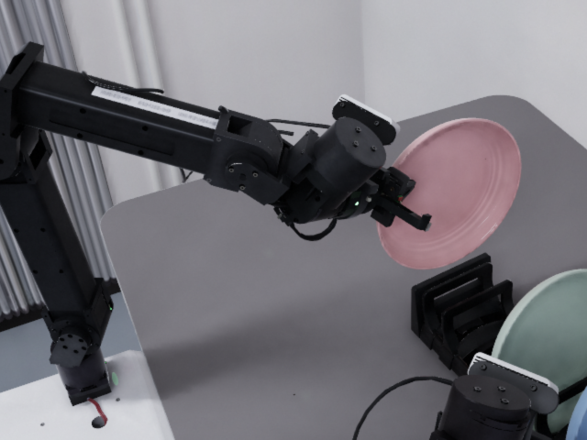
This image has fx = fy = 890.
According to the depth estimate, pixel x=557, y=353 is 995 millimeters from the camera.
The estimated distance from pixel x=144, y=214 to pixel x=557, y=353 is 685 millimeters.
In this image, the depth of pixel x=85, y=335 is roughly 1022 millimeters.
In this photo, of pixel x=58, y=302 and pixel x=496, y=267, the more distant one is pixel x=496, y=267.
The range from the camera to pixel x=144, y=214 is 1402 millimeters.
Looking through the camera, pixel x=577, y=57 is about 1376 millimeters away.
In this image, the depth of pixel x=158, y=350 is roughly 1175 millimeters.
